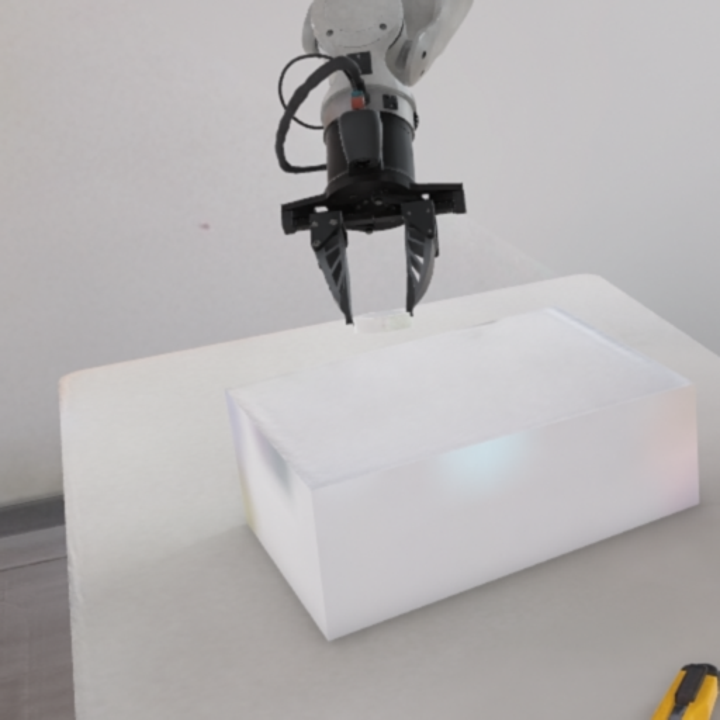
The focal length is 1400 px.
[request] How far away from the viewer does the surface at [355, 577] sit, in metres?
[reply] 1.063 m.
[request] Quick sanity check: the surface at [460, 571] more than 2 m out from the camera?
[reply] No.
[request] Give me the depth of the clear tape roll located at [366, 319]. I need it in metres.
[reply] 1.068 m.
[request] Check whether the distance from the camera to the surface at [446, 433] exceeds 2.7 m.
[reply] No.
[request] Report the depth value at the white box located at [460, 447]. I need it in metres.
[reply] 1.072 m.
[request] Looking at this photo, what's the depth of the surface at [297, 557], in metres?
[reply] 1.112 m.
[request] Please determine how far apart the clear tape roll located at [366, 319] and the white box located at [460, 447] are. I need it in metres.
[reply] 0.122 m.
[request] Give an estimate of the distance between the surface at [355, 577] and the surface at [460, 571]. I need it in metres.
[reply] 0.093 m.
